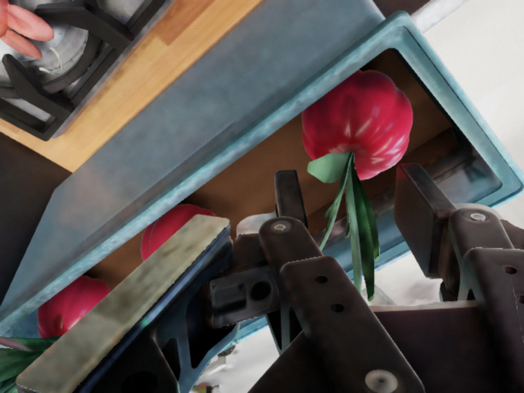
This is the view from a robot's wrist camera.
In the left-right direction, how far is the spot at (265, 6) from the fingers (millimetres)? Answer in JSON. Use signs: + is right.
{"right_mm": -24}
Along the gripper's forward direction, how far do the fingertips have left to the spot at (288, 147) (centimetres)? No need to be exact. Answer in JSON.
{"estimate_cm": 6}
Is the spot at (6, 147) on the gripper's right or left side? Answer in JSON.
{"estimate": "left"}
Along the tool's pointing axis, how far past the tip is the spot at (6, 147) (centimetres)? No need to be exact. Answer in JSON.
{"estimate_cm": 19}
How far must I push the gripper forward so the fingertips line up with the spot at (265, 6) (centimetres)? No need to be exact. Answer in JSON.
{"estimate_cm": 11}
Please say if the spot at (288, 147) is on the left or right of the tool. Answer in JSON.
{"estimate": "left"}
